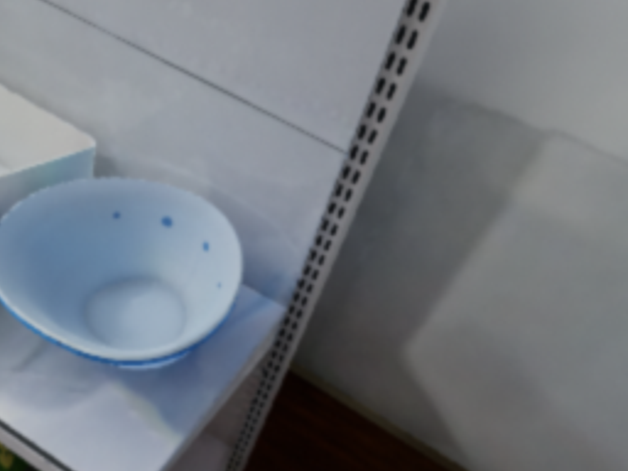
(1) From where this photo was taken, how far away is the light blue container at pixel [131, 239]? Reply in plain English.
Solution: Along the camera's viewing axis, the light blue container at pixel [131, 239] is 635 millimeters out.
(2) Depth-wise, the spot at pixel [506, 430] or the spot at pixel [607, 114]: which comes first? Reply in plain English.
Solution: Of the spot at pixel [506, 430] and the spot at pixel [607, 114], the one in front from the camera's view is the spot at pixel [607, 114].
(3) Looking at this photo, what's the depth of the spot at pixel [405, 369]? Reply in plain English.
Solution: Along the camera's viewing axis, the spot at pixel [405, 369] is 998 millimeters out.
(4) Can you tell me which is farther away, the spot at pixel [580, 182] or the spot at pixel [106, 435]? Reply in plain English.
Solution: In this photo, of the spot at pixel [580, 182] and the spot at pixel [106, 435], the more distant one is the spot at pixel [580, 182].
